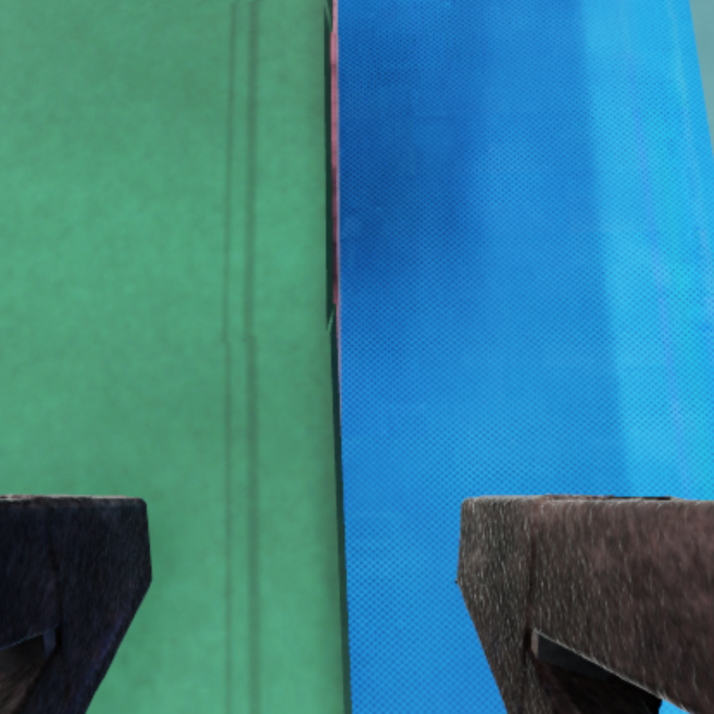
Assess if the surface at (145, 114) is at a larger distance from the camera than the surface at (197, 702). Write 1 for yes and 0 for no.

1

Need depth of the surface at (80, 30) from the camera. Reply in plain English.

The camera is 141 millimeters from the surface at (80, 30).

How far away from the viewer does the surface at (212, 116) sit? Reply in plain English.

About 136 millimeters from the camera.

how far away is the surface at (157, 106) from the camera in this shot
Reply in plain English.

I'd say 136 millimeters.

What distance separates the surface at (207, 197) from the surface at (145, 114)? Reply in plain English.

22 millimeters

